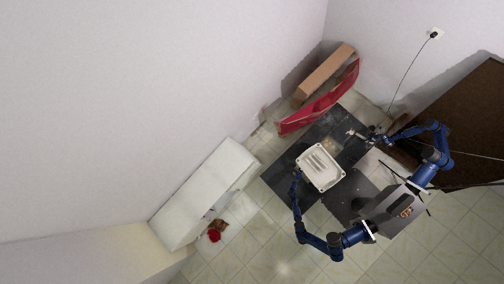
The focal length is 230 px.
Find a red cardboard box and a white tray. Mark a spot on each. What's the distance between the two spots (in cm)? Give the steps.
Red cardboard box: pixel (320, 105), depth ≈ 224.1 cm
White tray: pixel (326, 177), depth ≈ 216.2 cm
Offset across the image ≈ 67.8 cm
Depth offset = 224.1 − 216.2 = 7.9 cm
Total distance = √(offset across the image² + depth offset²) = √(67.8² + 7.9²) = 68.3 cm
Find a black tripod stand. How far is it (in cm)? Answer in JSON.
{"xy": [476, 185], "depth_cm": 142.4}
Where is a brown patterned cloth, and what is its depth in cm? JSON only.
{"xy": [214, 224], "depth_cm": 277.3}
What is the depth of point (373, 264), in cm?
241.7
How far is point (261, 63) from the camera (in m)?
1.934
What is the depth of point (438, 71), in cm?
177.9
